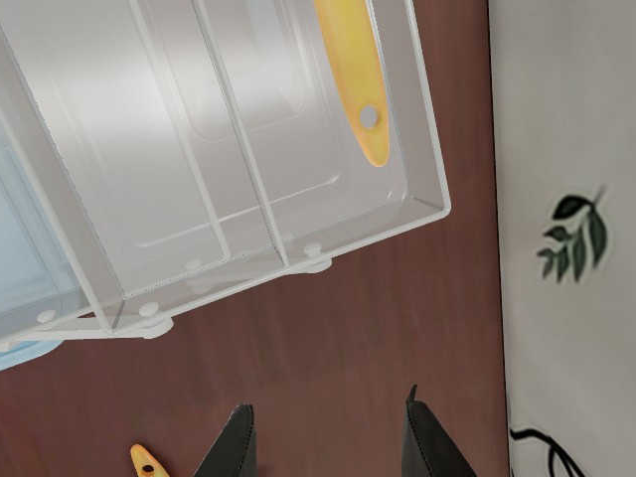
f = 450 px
- camera depth of the yellow paintbrush at (x=358, y=38): 140mm
- the spot at pixel (x=57, y=434) depth value: 254mm
- shallower of the spot at pixel (x=427, y=10) and the spot at pixel (x=579, y=24): The spot at pixel (x=579, y=24)
- measured depth of the spot at pixel (x=475, y=337): 314mm
- the spot at pixel (x=246, y=455) or the spot at pixel (x=496, y=62) nearer camera: The spot at pixel (x=246, y=455)
- the yellow paintbrush at (x=358, y=38) → the spot at pixel (x=496, y=62) length: 157mm
- the spot at pixel (x=443, y=476) depth: 73mm
- the spot at pixel (x=246, y=455)–the spot at pixel (x=57, y=434) distance: 232mm
